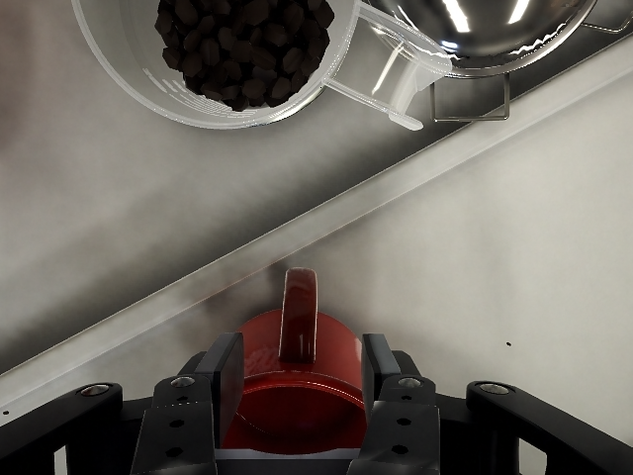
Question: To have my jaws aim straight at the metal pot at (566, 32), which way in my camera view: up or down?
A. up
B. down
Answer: A

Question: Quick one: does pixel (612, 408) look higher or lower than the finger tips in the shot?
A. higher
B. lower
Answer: B

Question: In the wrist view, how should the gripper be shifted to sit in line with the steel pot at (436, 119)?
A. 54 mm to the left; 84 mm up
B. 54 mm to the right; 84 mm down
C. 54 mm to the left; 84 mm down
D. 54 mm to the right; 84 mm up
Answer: D

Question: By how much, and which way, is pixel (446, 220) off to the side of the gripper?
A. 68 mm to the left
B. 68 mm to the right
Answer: B

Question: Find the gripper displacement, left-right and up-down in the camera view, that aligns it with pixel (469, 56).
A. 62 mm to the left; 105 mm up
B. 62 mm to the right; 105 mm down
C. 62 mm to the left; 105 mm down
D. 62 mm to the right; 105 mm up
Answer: D

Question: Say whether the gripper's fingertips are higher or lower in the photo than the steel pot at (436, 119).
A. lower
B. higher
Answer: A

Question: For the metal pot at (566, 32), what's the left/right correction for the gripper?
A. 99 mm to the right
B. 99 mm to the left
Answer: A

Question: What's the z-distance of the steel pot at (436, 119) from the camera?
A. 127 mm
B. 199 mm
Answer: B

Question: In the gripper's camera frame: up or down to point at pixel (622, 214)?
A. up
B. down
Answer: A

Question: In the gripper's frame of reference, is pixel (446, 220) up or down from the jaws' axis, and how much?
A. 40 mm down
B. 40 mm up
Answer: B

